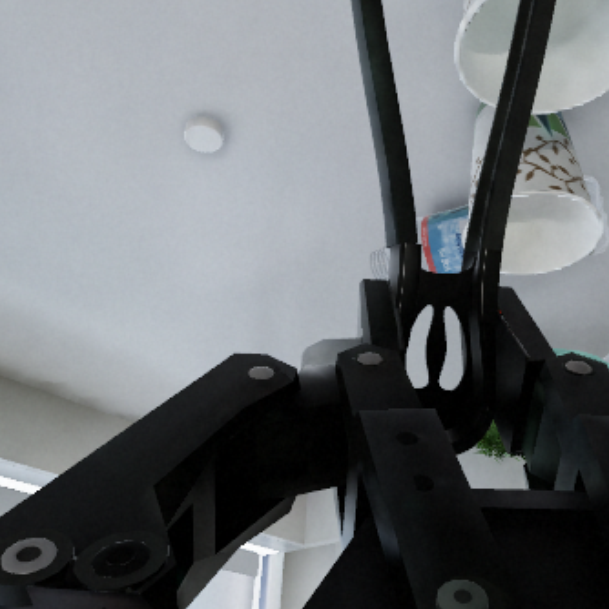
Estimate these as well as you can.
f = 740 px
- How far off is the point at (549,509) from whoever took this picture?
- 0.102 metres.
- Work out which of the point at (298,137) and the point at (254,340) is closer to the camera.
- The point at (298,137).
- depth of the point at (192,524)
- 0.105 metres.
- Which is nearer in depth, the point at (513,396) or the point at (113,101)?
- The point at (513,396).
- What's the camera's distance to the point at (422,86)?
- 0.510 metres.
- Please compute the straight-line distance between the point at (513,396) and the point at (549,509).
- 0.041 metres.
